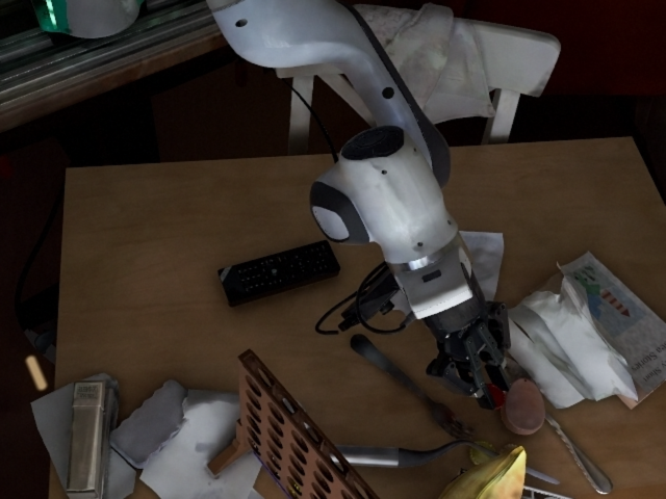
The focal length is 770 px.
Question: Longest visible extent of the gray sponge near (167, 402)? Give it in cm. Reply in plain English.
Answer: Best guess, 10.6cm.

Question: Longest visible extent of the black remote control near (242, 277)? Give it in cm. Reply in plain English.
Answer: Best guess, 16.2cm.

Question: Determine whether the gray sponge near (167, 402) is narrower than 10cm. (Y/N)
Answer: Y

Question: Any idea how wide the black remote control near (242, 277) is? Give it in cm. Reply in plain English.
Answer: 5.6cm or so.

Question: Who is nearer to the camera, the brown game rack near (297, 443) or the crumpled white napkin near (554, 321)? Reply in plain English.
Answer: The brown game rack is the nearer one.

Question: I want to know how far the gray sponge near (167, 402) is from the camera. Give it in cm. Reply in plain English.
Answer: 93.2cm, roughly.

